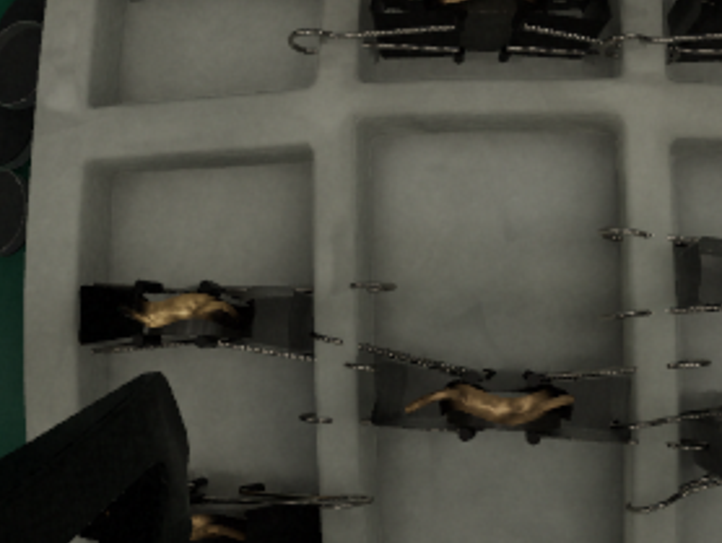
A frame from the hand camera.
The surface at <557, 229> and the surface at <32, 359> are 20 centimeters apart.
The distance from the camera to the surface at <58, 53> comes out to 30 centimeters.
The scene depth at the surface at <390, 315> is 29 centimeters.
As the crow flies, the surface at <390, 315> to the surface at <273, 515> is 8 centimeters.
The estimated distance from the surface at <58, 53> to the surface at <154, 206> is 7 centimeters.
